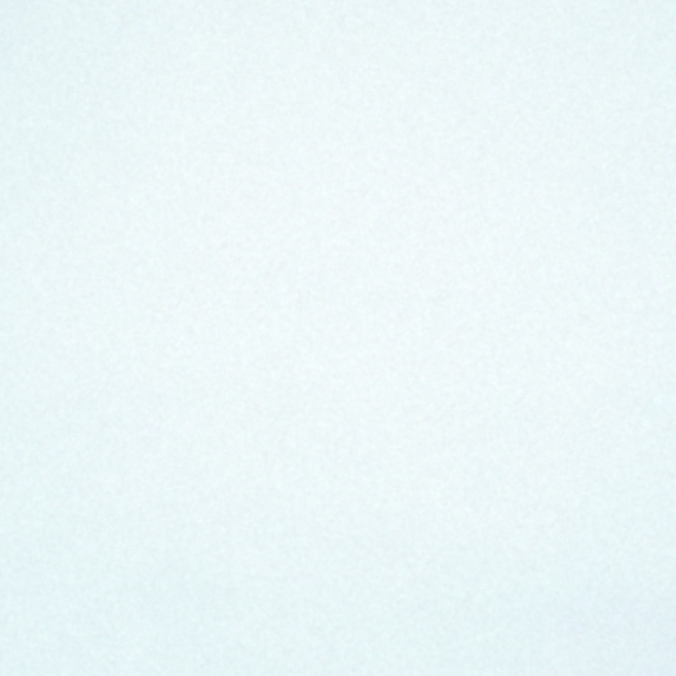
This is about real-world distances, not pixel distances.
Let me check the distance from the point at (203,184) to the point at (558,328). Around 7.6 cm, point to point.
Please determine how far apart the point at (269,396) and the point at (489,258) are. Approximately 6.6 cm.
Camera-to-point at (203,184) range? Roughly 27.9 cm from the viewpoint.
Estimate the camera's range to the point at (161,121). About 27.5 cm from the camera.
I wonder if the point at (180,117) is further away from the camera than the point at (189,470). No.
Depth estimate for the point at (558,328), please. The point at (558,328) sits about 26.1 cm away.
How far is the point at (269,396) from me, looking through this camera? It's about 30.2 cm away.
How far does the point at (489,258) lie from the point of view of this shot? Roughly 26.0 cm.
